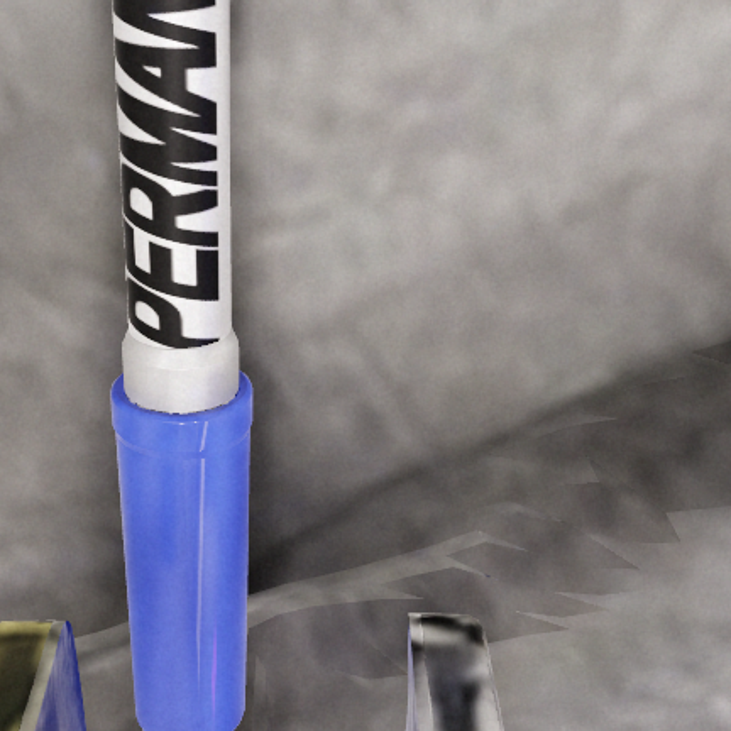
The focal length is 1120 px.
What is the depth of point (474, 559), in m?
0.137
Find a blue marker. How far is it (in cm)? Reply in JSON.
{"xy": [192, 117], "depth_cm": 10.4}
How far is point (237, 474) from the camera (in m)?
0.123
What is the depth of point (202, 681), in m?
0.132
